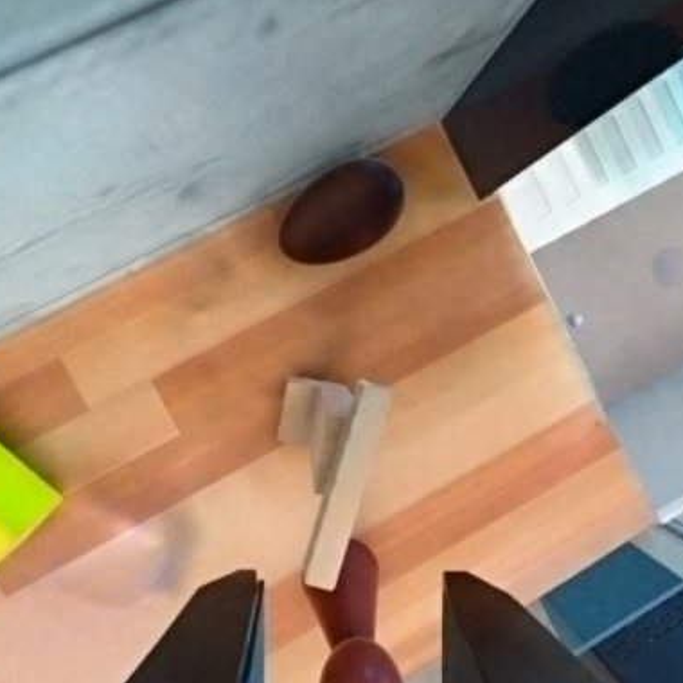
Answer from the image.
measured distance the spot at column 105, row 665 to the dark red egg at column 324, row 216:
237 mm.
the spot at column 412, row 238 or the wooden stick at column 340, row 513 farther away:
The spot at column 412, row 238.
more remote of the dark red egg at column 324, row 216 and the wooden block at column 302, row 405:
The wooden block.
farther from camera (the spot at column 349, row 631 vs the spot at column 184, row 477):
The spot at column 184, row 477.
straight-line distance the wooden stick at column 340, row 513 to the wooden block at column 302, row 405:
57 mm.
depth of the spot at column 105, row 665:
180 mm.
